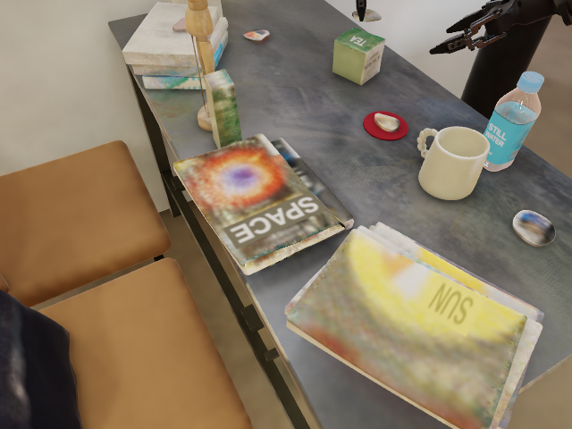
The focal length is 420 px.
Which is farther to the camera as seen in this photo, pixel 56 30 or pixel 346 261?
pixel 56 30

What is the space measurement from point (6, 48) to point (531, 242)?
1219mm

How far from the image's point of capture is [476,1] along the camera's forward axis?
5.709 feet

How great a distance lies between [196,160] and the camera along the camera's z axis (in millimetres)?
668

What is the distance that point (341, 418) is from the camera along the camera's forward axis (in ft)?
1.520

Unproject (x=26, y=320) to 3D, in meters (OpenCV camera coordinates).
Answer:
(-0.431, 0.176, 0.691)

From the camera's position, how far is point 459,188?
2.159ft

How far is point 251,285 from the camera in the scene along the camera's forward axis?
0.574 m

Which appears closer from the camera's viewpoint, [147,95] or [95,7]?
[147,95]

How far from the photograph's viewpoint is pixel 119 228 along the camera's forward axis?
1025 mm

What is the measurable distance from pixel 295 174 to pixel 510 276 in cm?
34.3

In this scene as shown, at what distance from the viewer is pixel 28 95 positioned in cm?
112.6

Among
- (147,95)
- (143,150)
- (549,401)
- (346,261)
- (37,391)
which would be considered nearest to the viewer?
(346,261)

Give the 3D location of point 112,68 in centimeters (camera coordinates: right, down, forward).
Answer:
(-49.5, -41.7, 118.8)

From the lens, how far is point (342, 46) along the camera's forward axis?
881 millimetres

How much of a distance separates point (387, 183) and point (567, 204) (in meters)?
0.291

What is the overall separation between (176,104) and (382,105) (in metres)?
0.421
